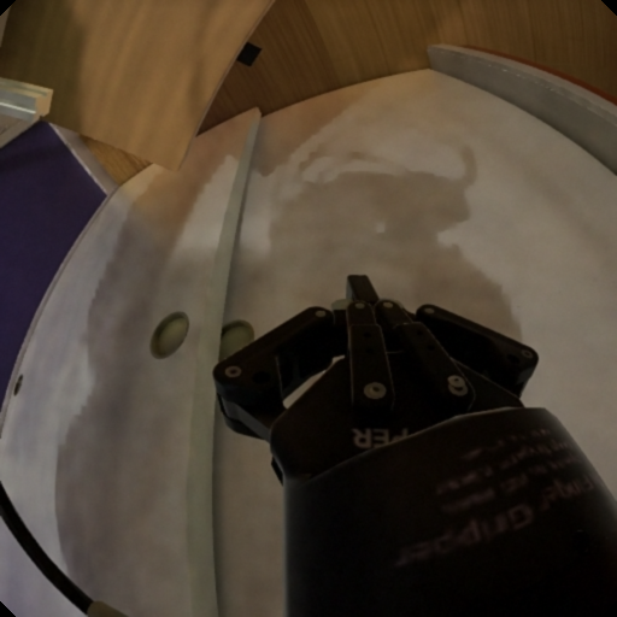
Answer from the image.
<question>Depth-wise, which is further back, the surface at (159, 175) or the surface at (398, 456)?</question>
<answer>Depth comparison of the surface at (159, 175) and the surface at (398, 456): the farther is the surface at (159, 175).</answer>
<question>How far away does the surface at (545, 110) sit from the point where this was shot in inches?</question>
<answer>The range from the camera to the surface at (545, 110) is 13.9 inches.</answer>
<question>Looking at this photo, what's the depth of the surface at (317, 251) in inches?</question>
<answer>The estimated depth of the surface at (317, 251) from the camera is 14.2 inches.</answer>
